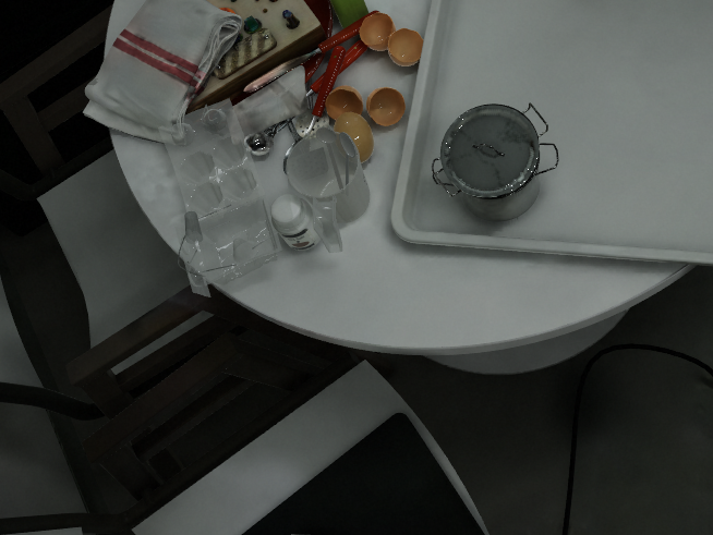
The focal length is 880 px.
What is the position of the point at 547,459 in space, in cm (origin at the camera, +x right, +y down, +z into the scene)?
(34.6, 34.7, 155.9)

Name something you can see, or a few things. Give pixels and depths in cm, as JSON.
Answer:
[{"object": "red handled utensil", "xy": [273, 72], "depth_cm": 106.1}, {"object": "white towel", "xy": [186, 51], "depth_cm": 104.9}]

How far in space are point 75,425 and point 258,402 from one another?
39.0cm

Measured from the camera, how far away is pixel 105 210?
1.545m

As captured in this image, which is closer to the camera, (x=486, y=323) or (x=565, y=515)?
(x=486, y=323)

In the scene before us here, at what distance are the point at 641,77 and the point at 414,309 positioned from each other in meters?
0.369

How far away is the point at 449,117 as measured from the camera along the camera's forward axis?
1.016 meters

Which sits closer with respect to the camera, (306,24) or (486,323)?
(486,323)

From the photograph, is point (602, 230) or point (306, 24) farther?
point (306, 24)

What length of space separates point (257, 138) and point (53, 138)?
900 mm

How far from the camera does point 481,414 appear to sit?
161.8 cm

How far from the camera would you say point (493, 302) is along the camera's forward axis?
92.6cm

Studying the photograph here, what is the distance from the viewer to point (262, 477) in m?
1.277

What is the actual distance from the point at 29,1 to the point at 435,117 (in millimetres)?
878

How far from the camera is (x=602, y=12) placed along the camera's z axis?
1016 mm

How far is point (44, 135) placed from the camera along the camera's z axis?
1520 mm

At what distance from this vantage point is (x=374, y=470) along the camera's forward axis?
120.8cm

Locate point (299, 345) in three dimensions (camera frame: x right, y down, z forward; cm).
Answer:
(-9.0, 12.5, 139.9)
